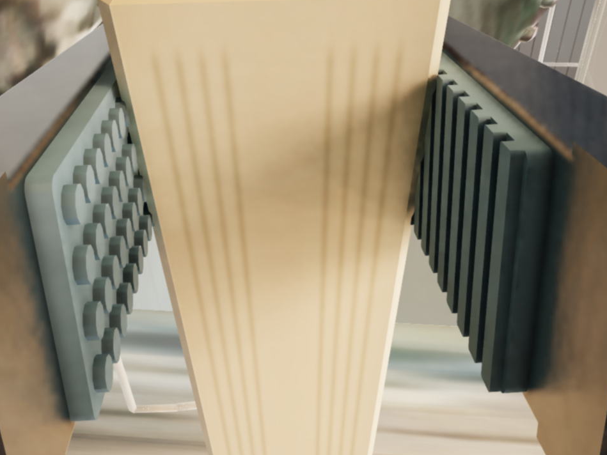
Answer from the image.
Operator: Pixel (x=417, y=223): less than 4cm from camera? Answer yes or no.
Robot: No
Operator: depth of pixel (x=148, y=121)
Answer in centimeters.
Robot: 8
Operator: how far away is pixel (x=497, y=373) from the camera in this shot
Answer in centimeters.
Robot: 6
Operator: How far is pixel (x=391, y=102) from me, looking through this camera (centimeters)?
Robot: 8
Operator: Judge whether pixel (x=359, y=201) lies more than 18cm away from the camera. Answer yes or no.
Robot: No
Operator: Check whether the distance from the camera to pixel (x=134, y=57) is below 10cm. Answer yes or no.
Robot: Yes
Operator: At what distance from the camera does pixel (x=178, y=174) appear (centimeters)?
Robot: 9
